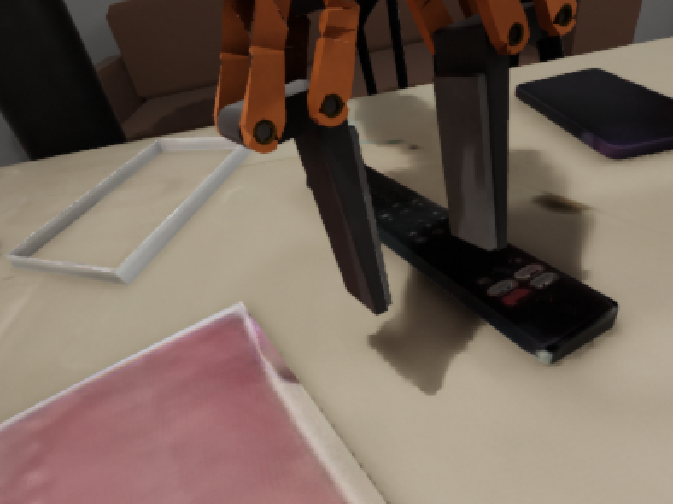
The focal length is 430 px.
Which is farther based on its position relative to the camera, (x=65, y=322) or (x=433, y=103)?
(x=433, y=103)

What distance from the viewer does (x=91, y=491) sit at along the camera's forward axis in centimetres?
17.1

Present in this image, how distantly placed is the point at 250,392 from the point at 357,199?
0.121 meters

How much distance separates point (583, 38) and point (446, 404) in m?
1.628

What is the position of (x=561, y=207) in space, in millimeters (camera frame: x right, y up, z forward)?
(139, 30, 297)

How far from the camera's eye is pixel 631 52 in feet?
1.606

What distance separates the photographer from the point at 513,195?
31.5 centimetres

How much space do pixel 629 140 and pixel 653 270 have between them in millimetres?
129

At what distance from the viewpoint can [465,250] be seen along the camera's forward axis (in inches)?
9.98

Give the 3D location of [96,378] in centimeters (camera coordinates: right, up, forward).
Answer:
(-13.2, -6.8, 21.7)

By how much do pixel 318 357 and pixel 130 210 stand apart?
0.872 ft

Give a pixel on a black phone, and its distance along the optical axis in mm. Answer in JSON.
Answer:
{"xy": [626, 117], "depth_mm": 358}

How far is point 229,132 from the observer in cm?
10.9

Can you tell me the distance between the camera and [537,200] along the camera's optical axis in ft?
1.005

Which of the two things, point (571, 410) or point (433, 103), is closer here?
point (571, 410)

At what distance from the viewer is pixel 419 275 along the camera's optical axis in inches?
10.38

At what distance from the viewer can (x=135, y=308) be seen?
0.898 ft

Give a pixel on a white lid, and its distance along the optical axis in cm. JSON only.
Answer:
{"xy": [26, 248], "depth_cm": 34.3}
